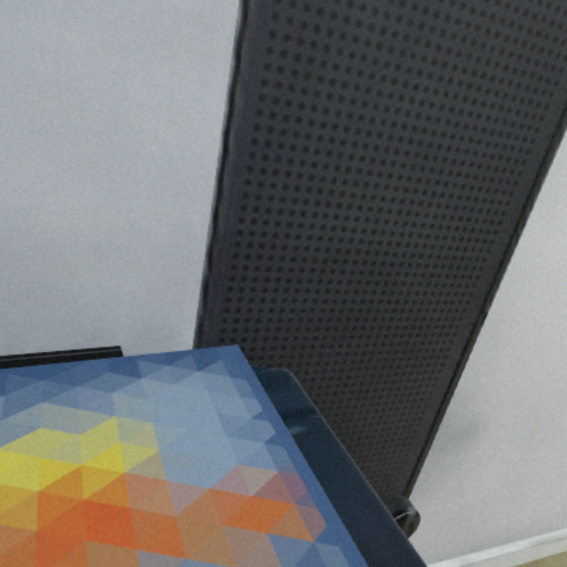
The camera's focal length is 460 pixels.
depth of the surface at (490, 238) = 45cm.
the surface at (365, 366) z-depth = 47cm.
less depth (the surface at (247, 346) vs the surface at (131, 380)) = The surface at (131, 380).
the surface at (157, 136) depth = 31cm.
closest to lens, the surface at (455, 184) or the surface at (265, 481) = The surface at (265, 481).
